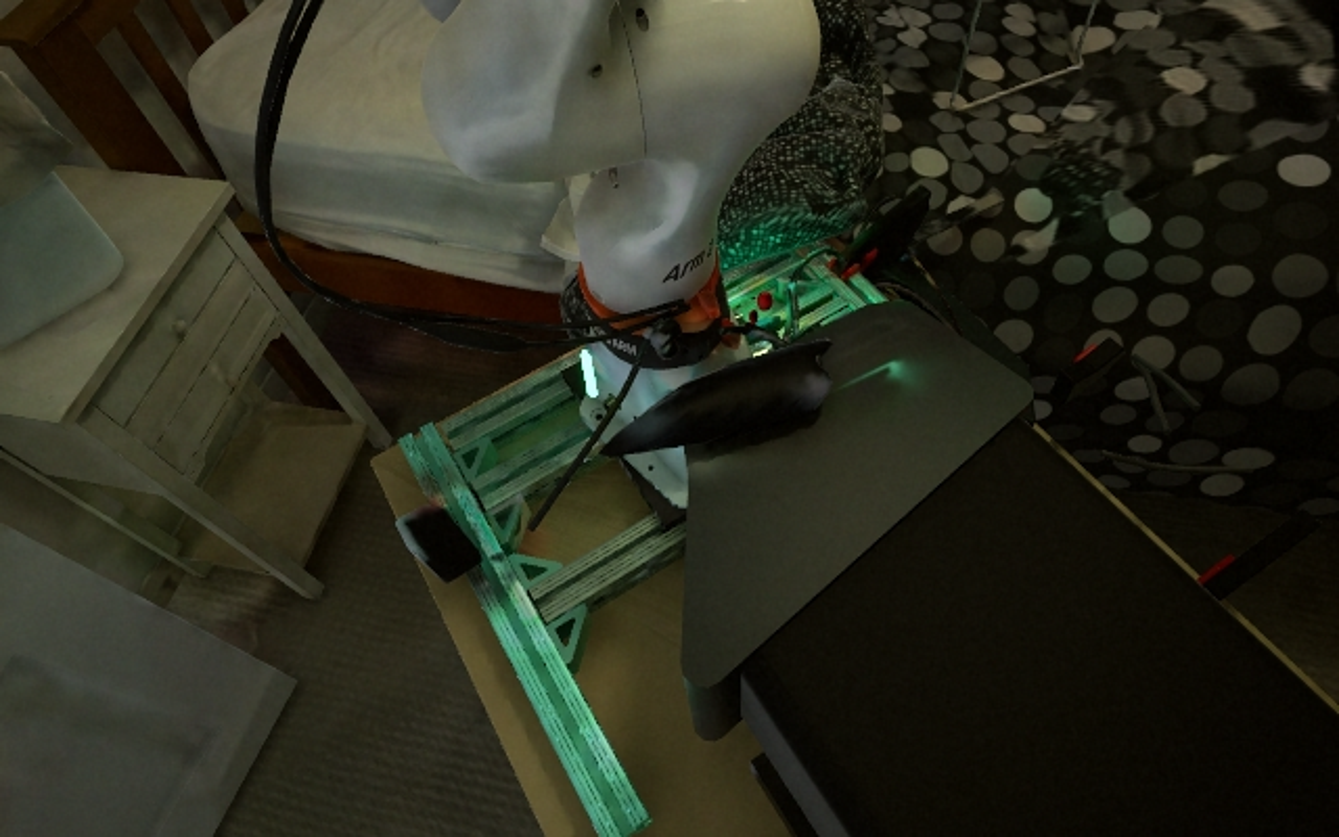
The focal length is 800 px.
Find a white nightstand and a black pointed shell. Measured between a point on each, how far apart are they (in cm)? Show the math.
White nightstand: at (187, 367), depth ≈ 111.2 cm
Black pointed shell: at (727, 404), depth ≈ 54.6 cm
Offset in the image plane ≈ 71.6 cm
Depth offset = 111.2 − 54.6 = 56.6 cm
Total distance = √(offset in the image plane² + depth offset²) = √(71.6² + 56.6²) = 91.3 cm
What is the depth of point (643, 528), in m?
0.71
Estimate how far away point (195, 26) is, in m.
1.23
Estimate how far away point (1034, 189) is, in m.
0.95
